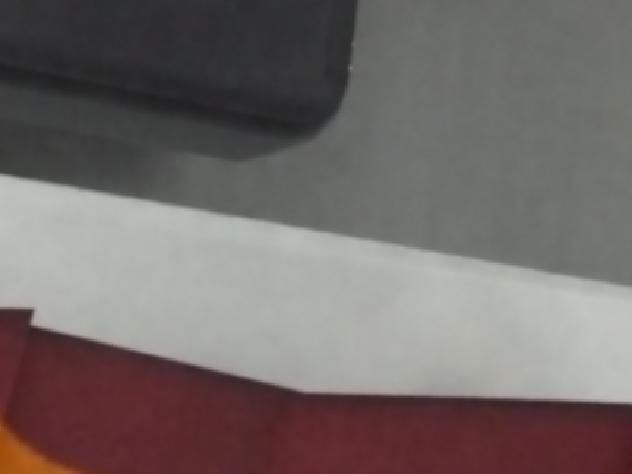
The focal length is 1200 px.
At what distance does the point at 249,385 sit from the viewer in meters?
0.249

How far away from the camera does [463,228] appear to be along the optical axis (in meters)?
1.236

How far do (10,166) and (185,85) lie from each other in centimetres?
27.8

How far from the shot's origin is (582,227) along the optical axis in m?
1.291

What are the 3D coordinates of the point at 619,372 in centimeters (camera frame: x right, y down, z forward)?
(9.3, 4.2, 38.5)

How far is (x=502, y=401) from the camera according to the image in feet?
0.847

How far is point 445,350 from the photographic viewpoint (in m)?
0.362

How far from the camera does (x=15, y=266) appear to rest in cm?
31.3

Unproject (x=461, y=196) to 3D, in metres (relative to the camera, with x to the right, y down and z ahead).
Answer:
(0.145, -0.040, 1.238)

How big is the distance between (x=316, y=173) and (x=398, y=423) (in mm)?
925

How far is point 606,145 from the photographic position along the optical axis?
1312 millimetres

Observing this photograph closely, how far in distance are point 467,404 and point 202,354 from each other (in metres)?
0.098

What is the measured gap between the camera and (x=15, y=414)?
212 millimetres

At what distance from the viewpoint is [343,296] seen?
1.149ft

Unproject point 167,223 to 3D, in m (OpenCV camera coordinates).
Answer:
(-0.041, -0.004, 0.331)

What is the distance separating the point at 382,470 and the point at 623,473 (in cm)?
5.0
